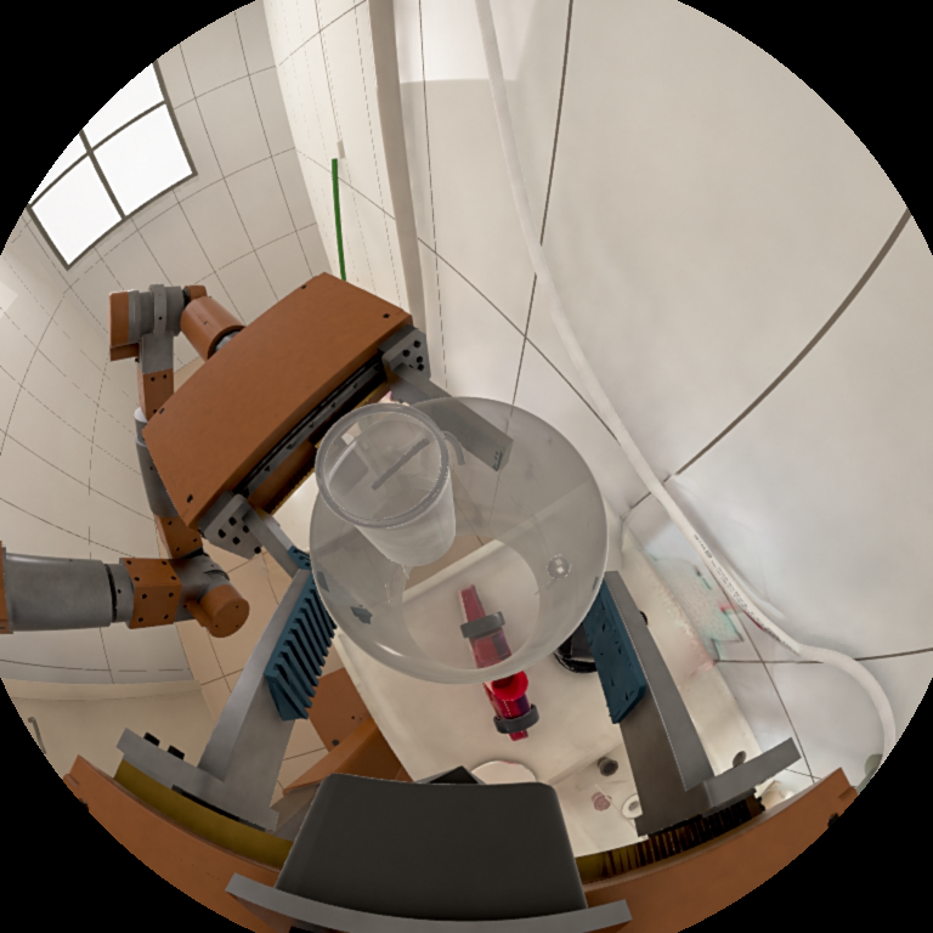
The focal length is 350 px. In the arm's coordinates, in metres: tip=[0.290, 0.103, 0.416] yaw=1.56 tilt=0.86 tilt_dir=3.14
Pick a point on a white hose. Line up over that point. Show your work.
White hose: at (637, 462)
Spot straight below the gripper: (465, 614)
Error right in the image ≈ 0.186 m
Error up in the image ≈ 0.147 m
Image right, in the arm's axes = (cos(yaw), sin(yaw)) = (cos(1.56), sin(1.56)) = (0.011, 1.000)
Image up, in the arm's axes = (-sin(yaw), cos(yaw)) = (-1.000, 0.011)
Move = error right × image right + error up × image up = 0.186 × (0.011, 1.000) + 0.147 × (-1.000, 0.011) = (-0.145, 0.188) m
Goal = tip + move = (0.290, 0.103) + (-0.145, 0.188) = (0.145, 0.291) m
Distance to move = √((-0.145)² + 0.188²) = 0.237 m
Lined up before moving (within 0.02 m)? 0.237 ≥ 0.02, so no
